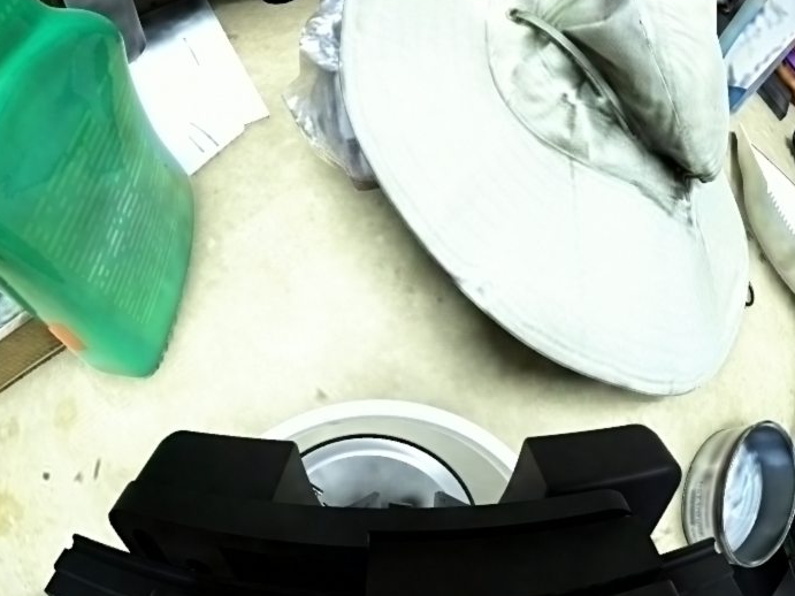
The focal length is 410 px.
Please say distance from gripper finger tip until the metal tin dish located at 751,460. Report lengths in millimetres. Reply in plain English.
That's about 234 millimetres.
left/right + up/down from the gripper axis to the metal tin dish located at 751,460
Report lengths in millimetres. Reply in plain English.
In the gripper's frame, pointing the fingers straight at the metal tin dish located at 751,460 calls for a shift of 228 millimetres to the right and 44 millimetres down.
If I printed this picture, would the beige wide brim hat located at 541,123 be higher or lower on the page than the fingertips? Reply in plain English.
In the picture, the beige wide brim hat located at 541,123 appears higher than the fingertips.
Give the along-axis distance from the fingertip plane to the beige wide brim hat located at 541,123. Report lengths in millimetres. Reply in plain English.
The beige wide brim hat located at 541,123: 90 millimetres.
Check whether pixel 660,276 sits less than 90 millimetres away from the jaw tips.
no
